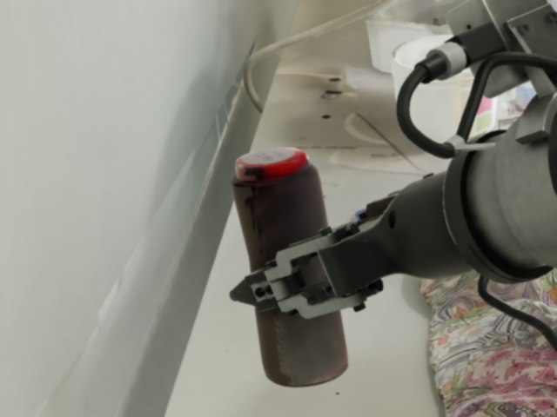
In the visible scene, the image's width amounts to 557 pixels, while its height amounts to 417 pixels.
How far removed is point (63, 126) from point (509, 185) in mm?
435

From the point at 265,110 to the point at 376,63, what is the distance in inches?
5.55

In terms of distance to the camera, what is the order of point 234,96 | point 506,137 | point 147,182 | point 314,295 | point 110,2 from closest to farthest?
point 506,137 → point 314,295 → point 110,2 → point 147,182 → point 234,96

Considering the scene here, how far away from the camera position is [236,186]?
29.21 inches

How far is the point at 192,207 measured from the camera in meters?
1.36

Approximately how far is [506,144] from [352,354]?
1.291 feet

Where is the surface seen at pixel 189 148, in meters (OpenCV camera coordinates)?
(-0.085, -0.058, 1.346)

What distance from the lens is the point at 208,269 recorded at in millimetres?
1441

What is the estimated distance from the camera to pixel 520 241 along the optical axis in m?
0.59

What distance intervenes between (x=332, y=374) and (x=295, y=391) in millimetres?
165

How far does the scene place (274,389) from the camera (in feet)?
3.05

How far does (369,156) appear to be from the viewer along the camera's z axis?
49.02 inches

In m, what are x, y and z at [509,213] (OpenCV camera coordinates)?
(0.097, 0.002, 0.590)

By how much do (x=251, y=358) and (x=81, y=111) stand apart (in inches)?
8.25

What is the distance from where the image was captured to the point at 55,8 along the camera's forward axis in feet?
3.03

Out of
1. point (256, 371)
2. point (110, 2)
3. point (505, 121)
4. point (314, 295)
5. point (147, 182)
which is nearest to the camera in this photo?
point (314, 295)

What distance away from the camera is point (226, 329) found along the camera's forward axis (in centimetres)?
100.0

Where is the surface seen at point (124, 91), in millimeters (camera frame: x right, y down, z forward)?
(-121, -92, 1104)

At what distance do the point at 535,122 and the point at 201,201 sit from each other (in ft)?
2.80

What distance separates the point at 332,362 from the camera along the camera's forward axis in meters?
0.76

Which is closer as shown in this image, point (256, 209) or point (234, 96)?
point (256, 209)

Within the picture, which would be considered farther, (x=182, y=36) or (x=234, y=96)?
(x=234, y=96)

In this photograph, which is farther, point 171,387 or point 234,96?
point 234,96
